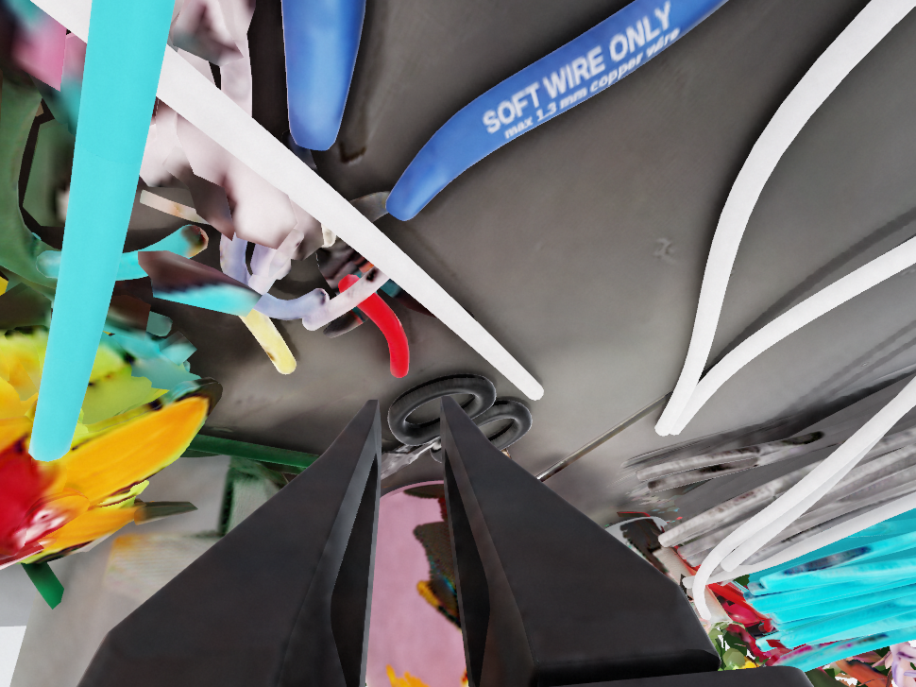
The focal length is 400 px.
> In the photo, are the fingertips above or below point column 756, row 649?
above
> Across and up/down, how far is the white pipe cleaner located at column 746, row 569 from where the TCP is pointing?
right 195 mm, down 166 mm
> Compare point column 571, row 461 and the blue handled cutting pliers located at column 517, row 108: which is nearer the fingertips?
the blue handled cutting pliers located at column 517, row 108
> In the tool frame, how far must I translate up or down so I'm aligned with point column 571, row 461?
down 102 mm
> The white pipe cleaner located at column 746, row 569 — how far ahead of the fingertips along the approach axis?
33 mm
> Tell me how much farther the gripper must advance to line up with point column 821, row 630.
7 mm
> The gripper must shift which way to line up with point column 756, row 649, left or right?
right
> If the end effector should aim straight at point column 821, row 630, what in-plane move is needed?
right 231 mm, down 189 mm
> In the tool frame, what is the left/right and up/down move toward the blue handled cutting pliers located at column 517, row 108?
right 25 mm, up 77 mm
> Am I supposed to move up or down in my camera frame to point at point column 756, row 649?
down
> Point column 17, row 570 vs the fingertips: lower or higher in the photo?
lower
